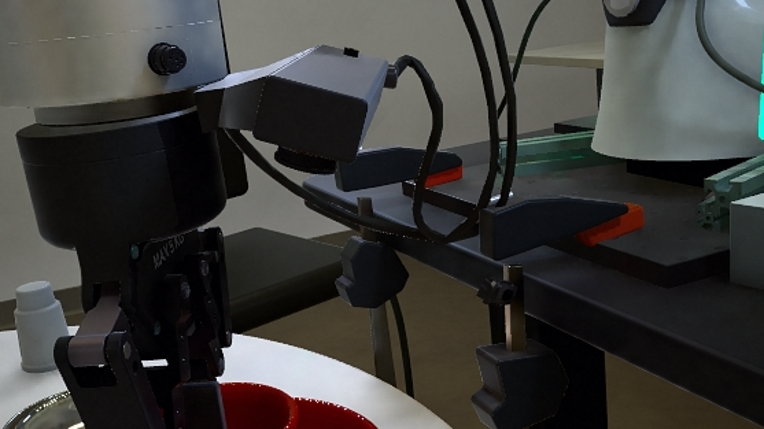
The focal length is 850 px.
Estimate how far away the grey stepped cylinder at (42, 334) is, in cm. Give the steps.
True size ≈ 7.7 cm
Opposite edges: (36, 281), (47, 371)
Size in pixels = sqrt((47 - 36)^2 + (371 - 281)^2) = 91 px
Depth = focal length * true size / size in pixels = 850 * 7.7 / 91 = 71.9 cm
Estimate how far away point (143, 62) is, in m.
0.30
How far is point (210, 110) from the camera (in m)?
0.30
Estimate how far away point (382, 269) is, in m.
0.65
